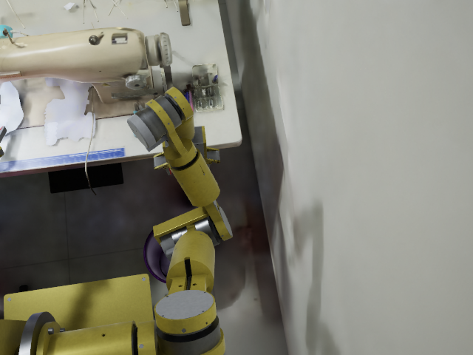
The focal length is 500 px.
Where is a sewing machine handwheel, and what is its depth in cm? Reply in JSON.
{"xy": [154, 48], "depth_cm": 123.2}
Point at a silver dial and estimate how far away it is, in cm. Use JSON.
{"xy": [131, 80], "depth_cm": 125.8}
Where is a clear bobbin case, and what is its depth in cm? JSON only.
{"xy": [206, 79], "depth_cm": 143.6}
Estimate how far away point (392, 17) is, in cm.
66.9
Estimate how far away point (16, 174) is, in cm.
134.6
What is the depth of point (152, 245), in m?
1.908
